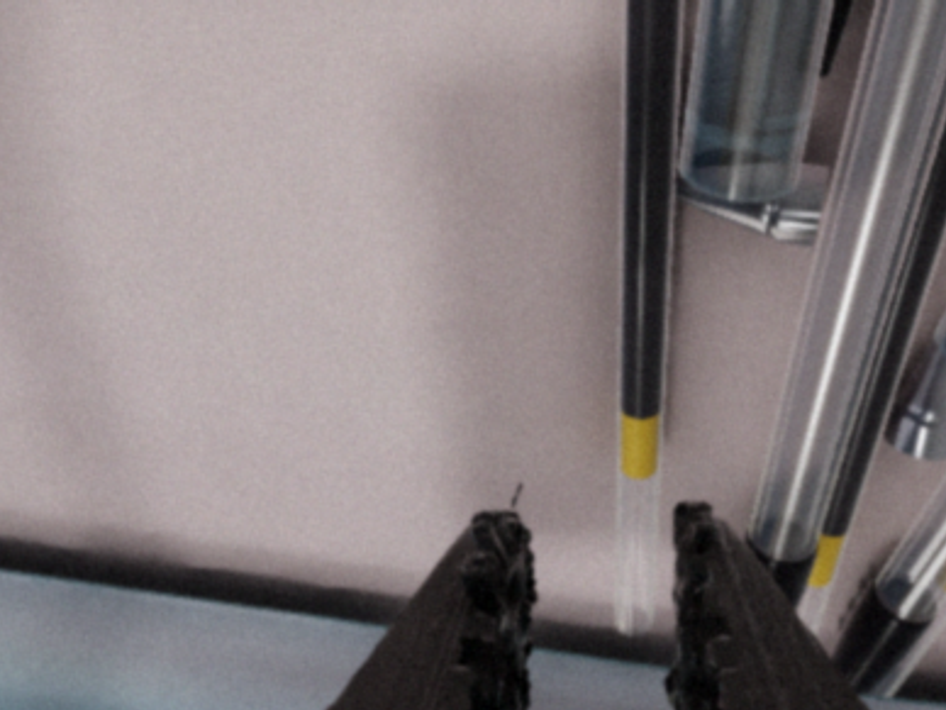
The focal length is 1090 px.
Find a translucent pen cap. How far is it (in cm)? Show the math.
Position in the image: (735, 159)
Edge pixels: (690, 87), (814, 103)
Apparent size = sqrt((814 - 690)**2 + (103 - 87)**2) = 125 px
True size ~ 1.1 cm
Depth = focal length * true size / apparent size = 1090 * 1.1 / 125 = 9.6 cm
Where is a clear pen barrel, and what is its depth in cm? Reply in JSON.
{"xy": [905, 123], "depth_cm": 10.1}
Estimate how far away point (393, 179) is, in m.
0.117
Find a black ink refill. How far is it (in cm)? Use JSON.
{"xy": [637, 589], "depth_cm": 14.9}
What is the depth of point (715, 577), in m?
0.082
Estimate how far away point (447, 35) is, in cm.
10.7
